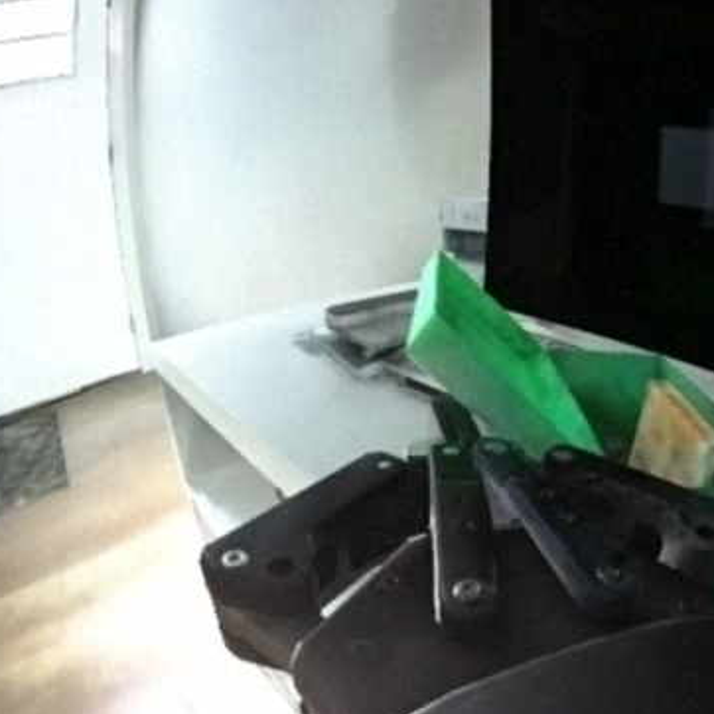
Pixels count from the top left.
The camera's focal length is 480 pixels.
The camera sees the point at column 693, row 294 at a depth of 28.9 cm.
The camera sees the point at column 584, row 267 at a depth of 36.0 cm.
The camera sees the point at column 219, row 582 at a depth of 7.9 cm.
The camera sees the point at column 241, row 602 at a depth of 7.9 cm.
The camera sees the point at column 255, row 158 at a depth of 114.8 cm.
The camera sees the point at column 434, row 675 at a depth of 5.8 cm.
